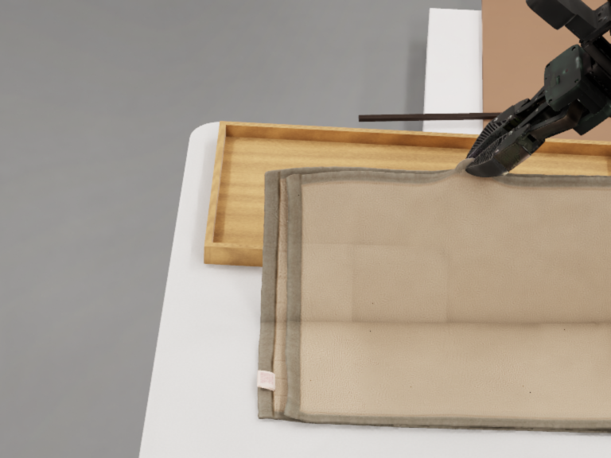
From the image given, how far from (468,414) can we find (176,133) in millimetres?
1923

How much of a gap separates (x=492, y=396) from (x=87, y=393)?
1.328 meters

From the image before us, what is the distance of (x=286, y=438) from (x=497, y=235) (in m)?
0.334

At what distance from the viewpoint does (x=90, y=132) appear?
4157mm

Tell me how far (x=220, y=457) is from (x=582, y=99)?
20.53 inches

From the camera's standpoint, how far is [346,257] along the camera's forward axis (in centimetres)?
243.4

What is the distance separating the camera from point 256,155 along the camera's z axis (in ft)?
8.855

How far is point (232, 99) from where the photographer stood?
4.260 m

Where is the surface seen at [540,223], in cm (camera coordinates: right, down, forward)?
(25.5, -0.6, 241.2)

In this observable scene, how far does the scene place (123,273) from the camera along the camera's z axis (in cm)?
381.1

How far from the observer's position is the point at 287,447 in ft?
7.486

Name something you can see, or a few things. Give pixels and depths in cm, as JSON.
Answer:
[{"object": "wooden tray wall", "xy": [366, 136], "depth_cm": 272.2}, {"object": "black rod", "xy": [406, 117], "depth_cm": 400.6}]

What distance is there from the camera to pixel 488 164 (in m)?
2.345

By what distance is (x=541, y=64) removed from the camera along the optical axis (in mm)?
4178

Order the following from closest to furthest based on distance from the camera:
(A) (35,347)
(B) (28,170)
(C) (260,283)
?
(C) (260,283)
(A) (35,347)
(B) (28,170)

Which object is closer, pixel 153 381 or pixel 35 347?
pixel 153 381

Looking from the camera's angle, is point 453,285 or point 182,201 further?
point 182,201

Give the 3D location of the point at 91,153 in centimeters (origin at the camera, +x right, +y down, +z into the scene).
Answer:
(-39.4, -14.0, 410.2)
